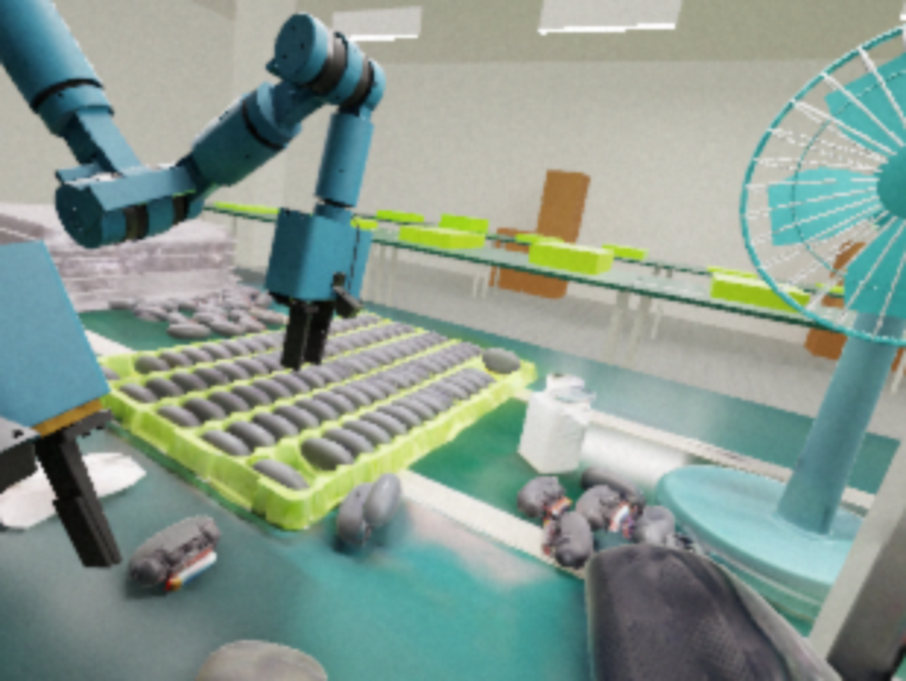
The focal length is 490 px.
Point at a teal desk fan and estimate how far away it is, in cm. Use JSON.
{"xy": [790, 527], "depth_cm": 47.2}
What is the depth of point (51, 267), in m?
0.246
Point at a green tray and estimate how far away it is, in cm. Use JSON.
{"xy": [232, 469], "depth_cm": 43.9}
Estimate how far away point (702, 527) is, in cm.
46.1
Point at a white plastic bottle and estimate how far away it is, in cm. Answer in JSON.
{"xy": [568, 398], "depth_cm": 49.4}
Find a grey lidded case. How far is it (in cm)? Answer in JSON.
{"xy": [153, 562], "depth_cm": 32.8}
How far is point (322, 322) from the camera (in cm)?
57.7
